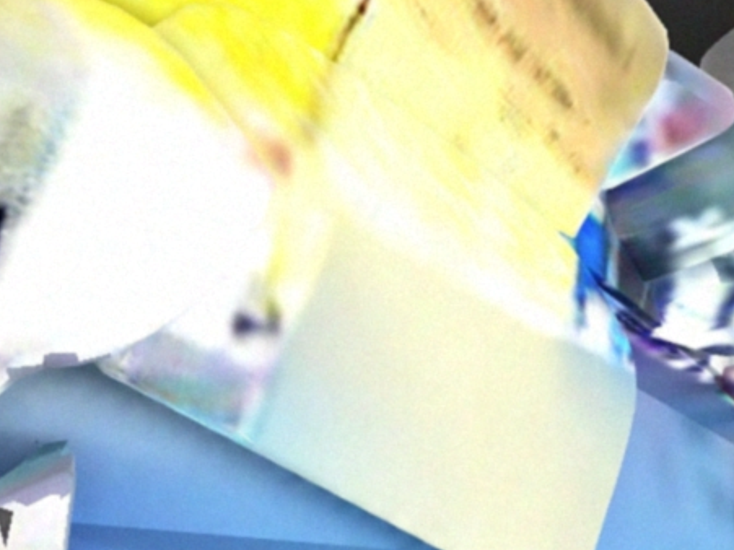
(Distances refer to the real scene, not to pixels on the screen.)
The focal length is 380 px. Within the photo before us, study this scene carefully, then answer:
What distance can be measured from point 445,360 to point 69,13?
27.0 centimetres

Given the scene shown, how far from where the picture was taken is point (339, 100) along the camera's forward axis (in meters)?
0.242

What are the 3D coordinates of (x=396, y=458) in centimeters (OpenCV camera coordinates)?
(1.3, 10.8, 22.7)

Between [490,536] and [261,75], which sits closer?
[261,75]

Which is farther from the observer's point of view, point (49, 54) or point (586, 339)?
point (586, 339)

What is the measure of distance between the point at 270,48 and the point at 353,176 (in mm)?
86

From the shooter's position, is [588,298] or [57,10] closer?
[57,10]

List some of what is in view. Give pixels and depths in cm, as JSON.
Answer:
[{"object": "cream rounded slab", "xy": [489, 319], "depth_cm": 30.6}]

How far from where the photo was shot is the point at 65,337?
119 millimetres

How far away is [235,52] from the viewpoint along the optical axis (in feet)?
0.647

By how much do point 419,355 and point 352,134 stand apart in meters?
0.143

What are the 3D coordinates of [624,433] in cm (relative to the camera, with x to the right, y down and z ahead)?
(23.9, 16.1, 44.5)

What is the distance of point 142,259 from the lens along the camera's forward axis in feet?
0.464

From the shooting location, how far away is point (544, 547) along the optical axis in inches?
12.69

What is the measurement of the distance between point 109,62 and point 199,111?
4.2 centimetres

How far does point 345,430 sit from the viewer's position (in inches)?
8.05

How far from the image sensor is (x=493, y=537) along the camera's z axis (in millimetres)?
282

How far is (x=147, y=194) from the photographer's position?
14.6 centimetres
